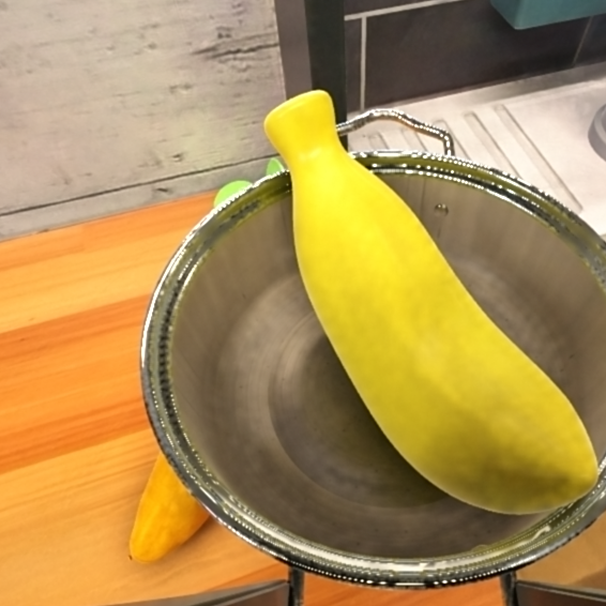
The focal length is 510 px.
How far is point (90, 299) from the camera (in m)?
0.210
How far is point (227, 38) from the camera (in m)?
0.189
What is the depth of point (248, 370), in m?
0.126
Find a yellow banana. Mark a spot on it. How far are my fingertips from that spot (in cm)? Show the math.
Where the fingertips would meet: pixel (392, 604), depth ≈ 8.7 cm
Yellow banana: pixel (473, 412), depth ≈ 8.1 cm
Ahead = object depth − fingertip depth = 8.1 − 8.7 = -0.6 cm
Right of the fingertips ≈ 1.3 cm
Down from the fingertips ≈ -3.4 cm
Distance = √(ahead² + right² + down²) = √((-0.6)² + 1.3² + (-3.4)²) = 3.7 cm
